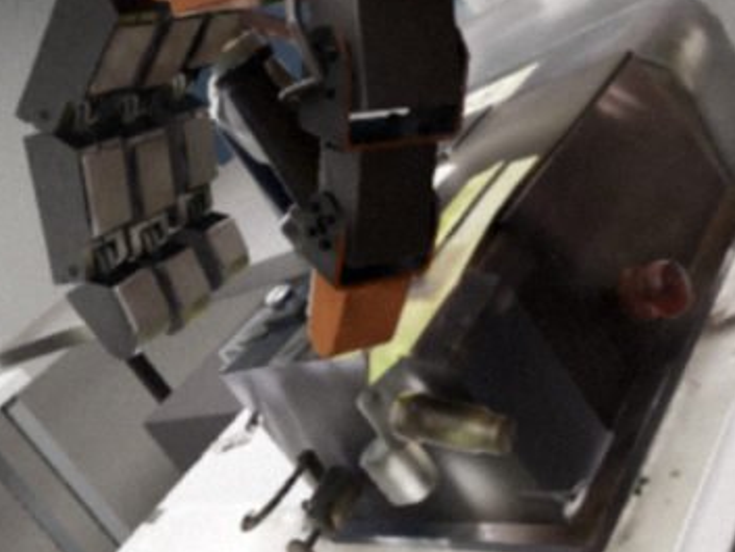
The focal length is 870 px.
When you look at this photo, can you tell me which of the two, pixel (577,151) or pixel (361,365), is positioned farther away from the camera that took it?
Pixel (577,151) is the more distant one.
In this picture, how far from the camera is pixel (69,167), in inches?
I'd say 13 inches.
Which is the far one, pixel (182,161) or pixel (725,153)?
It would be pixel (725,153).
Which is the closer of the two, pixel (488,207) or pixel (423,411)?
Pixel (423,411).
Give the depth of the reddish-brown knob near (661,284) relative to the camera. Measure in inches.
20 inches from the camera.
